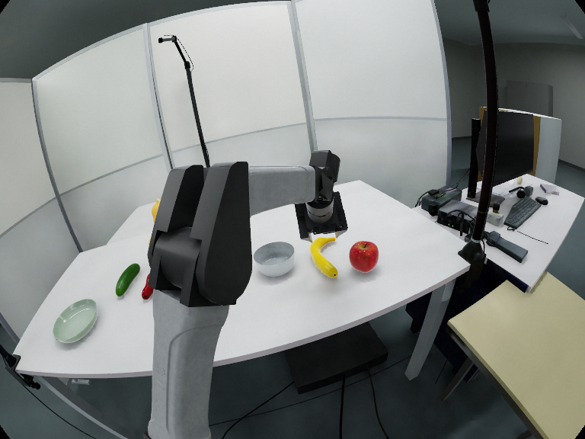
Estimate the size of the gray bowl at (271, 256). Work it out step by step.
Actual size ~ 10.8 cm
Edge pixels: (255, 263), (294, 254)
Apparent size = sqrt((294 - 255)**2 + (263 - 254)**2) = 40 px
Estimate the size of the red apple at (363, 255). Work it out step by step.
Actual size ~ 8.2 cm
Edge pixels: (363, 240), (363, 272)
Apparent size = 272 - 240 = 32 px
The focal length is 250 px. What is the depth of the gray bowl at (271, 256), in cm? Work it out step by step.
Distance = focal length * actual size / apparent size = 250 * 10.8 / 40 = 67.5 cm
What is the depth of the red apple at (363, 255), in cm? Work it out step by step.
Distance = focal length * actual size / apparent size = 250 * 8.2 / 32 = 64.1 cm
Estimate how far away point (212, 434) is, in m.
0.798
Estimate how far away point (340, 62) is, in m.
1.379
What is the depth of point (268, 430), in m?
0.822
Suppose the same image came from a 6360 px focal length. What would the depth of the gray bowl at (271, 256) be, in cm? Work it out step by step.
Distance = focal length * actual size / apparent size = 6360 * 10.8 / 40 = 1717.2 cm
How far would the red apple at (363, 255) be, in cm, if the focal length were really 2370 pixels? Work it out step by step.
Distance = focal length * actual size / apparent size = 2370 * 8.2 / 32 = 607.3 cm
